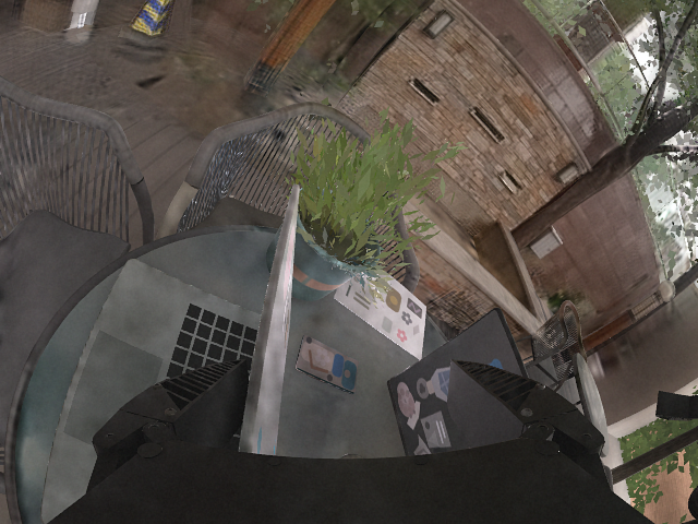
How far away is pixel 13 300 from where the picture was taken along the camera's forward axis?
12.74 inches

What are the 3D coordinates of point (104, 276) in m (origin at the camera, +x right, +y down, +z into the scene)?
(-0.277, 0.017, 0.263)

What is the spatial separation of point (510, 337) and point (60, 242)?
82.3 cm

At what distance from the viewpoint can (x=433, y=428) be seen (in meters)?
0.33

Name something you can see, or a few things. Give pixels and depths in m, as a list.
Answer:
- green plant [339,216]: 0.364 m
- chair [219,137]: 0.542 m

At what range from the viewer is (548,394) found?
81 millimetres

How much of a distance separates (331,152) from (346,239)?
0.493 ft

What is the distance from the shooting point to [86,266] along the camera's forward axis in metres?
0.48

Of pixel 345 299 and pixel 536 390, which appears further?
pixel 345 299

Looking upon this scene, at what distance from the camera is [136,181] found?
459 millimetres

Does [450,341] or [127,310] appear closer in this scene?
[127,310]

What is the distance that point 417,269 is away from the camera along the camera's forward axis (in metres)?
0.76

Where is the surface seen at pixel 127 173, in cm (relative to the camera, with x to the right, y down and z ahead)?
(-41.2, -16.5, 43.8)

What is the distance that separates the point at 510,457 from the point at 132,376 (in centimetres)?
30.6

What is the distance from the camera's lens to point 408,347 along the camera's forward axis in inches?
20.76

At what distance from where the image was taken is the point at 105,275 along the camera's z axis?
0.868 feet

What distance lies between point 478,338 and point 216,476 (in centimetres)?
29.1

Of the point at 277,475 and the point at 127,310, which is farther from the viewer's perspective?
the point at 127,310
